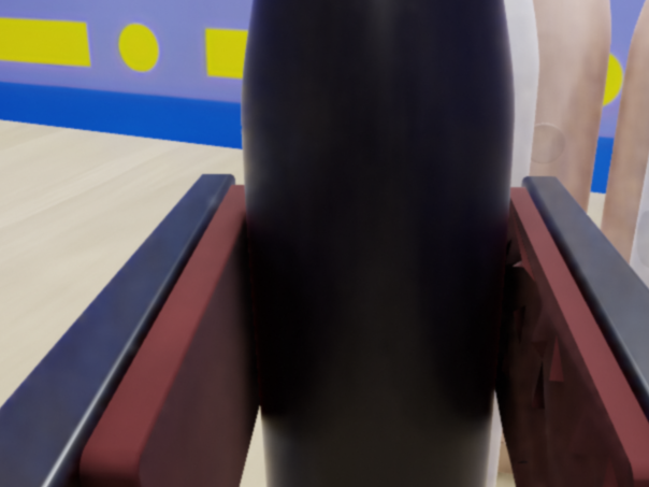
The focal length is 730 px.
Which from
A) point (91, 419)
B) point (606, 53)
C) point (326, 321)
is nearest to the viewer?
point (91, 419)

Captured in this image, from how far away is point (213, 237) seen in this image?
6.3cm

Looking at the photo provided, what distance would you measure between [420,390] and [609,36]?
124mm

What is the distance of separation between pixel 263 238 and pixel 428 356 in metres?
0.02

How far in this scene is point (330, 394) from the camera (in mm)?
63

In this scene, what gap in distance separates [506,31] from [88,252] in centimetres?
30.9

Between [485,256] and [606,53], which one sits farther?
[606,53]

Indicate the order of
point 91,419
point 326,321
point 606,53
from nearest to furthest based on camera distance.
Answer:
point 91,419 → point 326,321 → point 606,53

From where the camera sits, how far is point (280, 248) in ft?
0.20

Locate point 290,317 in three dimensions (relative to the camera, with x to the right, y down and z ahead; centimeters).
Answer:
(-0.3, 0.6, 6.2)

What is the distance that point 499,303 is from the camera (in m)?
0.07

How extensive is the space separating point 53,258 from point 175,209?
0.947ft

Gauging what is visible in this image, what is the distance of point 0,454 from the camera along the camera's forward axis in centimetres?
3.7

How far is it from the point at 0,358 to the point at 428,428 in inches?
9.13

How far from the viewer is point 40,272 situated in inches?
12.67

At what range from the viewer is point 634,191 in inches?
6.20

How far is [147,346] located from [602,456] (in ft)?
0.09

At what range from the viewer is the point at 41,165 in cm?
45.9

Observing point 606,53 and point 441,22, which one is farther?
point 606,53

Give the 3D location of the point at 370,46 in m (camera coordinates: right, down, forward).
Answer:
(0.003, -0.014, 0.051)

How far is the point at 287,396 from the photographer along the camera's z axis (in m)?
0.07

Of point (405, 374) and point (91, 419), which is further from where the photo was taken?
point (405, 374)

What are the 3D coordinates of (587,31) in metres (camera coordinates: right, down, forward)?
(0.055, -0.045, 0.153)
